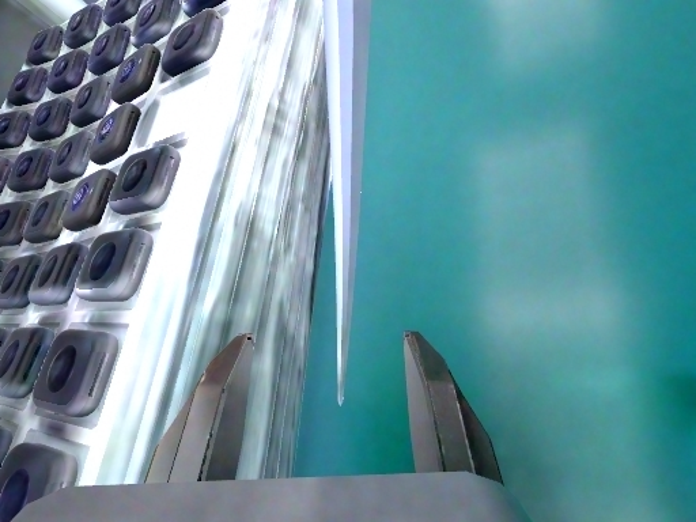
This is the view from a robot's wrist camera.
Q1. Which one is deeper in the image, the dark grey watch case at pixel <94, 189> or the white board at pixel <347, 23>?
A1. The dark grey watch case

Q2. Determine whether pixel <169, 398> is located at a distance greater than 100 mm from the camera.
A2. Yes

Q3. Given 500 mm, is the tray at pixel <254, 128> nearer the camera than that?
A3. Yes

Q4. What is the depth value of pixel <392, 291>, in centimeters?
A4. 26.0 cm

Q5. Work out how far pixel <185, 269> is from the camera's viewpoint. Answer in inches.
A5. 8.4 in

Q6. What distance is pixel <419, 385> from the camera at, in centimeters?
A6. 11.1 cm

